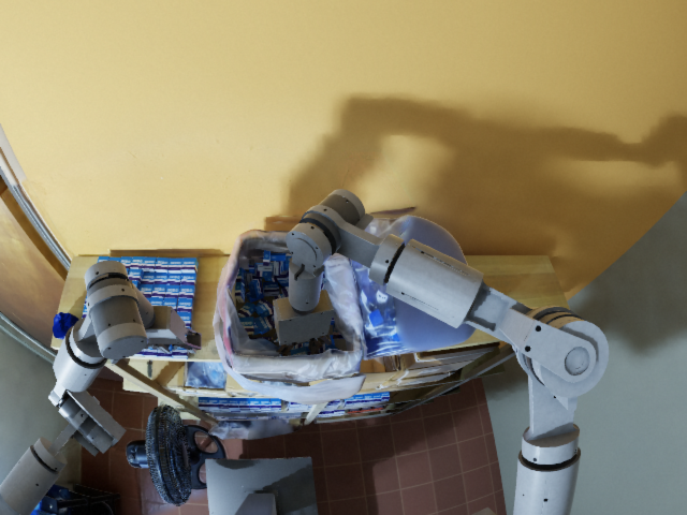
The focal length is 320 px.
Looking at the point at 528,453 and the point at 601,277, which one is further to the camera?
the point at 601,277

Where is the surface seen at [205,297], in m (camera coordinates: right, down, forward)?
(-0.334, 0.097, 0.733)

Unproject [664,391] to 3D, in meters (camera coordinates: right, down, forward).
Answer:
(1.432, 0.595, 0.845)

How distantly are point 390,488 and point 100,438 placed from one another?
200.6 centimetres

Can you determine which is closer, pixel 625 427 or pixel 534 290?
pixel 534 290

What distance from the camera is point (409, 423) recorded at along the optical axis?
2.06 metres

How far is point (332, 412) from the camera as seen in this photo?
1632mm

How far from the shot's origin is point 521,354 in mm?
275

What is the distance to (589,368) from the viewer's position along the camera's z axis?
19.8 centimetres

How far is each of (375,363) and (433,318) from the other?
0.59 metres

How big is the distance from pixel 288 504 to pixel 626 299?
77.61 inches

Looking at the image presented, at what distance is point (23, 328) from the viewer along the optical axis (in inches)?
41.51

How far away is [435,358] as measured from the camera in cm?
84.9

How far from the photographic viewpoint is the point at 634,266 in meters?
1.10

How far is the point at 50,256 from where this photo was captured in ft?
2.12

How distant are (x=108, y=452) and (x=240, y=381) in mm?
1987

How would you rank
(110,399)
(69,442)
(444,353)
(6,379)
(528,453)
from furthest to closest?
(110,399) → (69,442) → (6,379) → (444,353) → (528,453)
